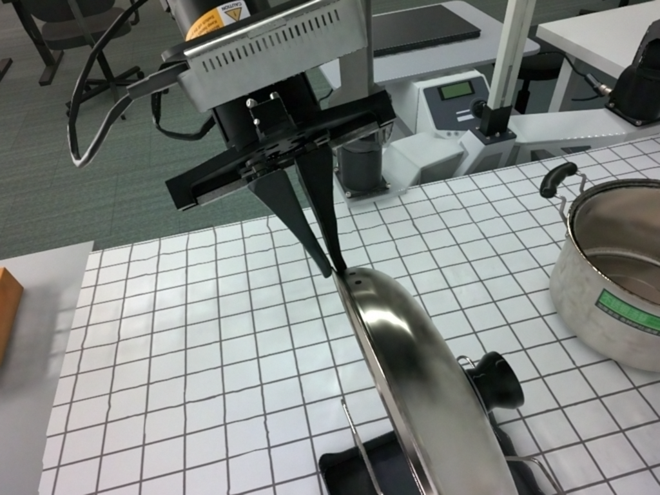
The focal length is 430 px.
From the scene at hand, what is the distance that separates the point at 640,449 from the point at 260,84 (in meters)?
0.531

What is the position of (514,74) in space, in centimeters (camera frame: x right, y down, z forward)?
(33.4, -31.4, 78.4)

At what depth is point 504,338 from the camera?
56.1 cm

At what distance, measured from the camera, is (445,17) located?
3.819ft

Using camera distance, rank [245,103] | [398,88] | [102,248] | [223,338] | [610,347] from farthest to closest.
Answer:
1. [102,248]
2. [398,88]
3. [223,338]
4. [610,347]
5. [245,103]

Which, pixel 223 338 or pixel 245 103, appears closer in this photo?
pixel 245 103

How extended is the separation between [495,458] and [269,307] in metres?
0.470

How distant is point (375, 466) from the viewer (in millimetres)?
462

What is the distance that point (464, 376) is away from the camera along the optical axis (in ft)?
0.661

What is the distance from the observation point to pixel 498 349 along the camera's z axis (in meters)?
0.551

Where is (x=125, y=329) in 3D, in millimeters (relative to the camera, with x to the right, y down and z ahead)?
(-292, 117, 617)

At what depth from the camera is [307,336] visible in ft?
1.925

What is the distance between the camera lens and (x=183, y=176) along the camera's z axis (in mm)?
256

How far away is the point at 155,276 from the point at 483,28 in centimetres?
102.8

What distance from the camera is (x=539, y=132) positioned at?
0.979m

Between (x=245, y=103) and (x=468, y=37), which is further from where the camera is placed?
(x=468, y=37)

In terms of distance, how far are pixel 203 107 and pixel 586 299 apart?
49.4 centimetres
